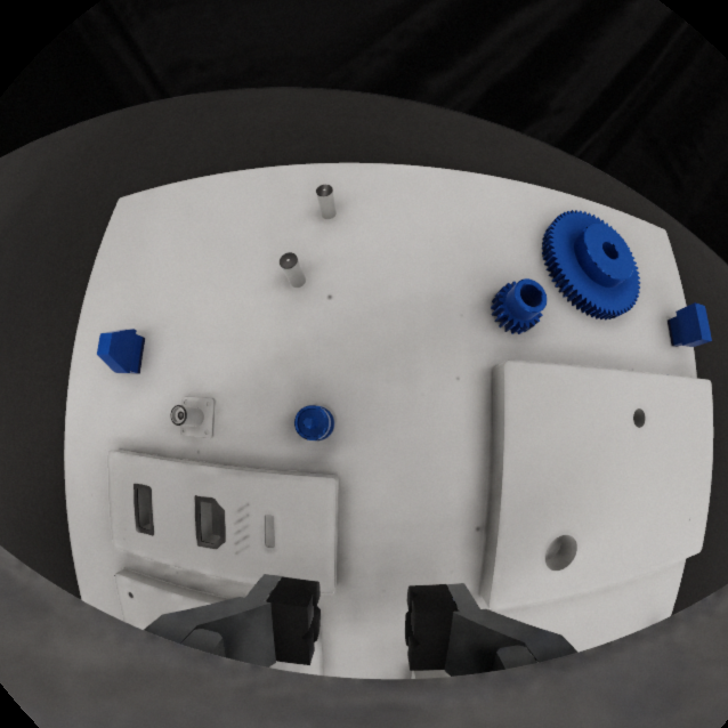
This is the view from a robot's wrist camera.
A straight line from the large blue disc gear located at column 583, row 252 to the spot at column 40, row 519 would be thirty-seven centimetres long.
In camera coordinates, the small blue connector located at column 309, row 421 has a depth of eleven centimetres.
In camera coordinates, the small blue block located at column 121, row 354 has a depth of twelve centimetres.
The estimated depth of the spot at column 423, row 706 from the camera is two centimetres.
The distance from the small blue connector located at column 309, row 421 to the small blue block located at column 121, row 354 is ten centimetres.
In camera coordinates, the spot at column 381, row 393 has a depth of fourteen centimetres.
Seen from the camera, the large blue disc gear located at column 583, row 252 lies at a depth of thirteen centimetres.
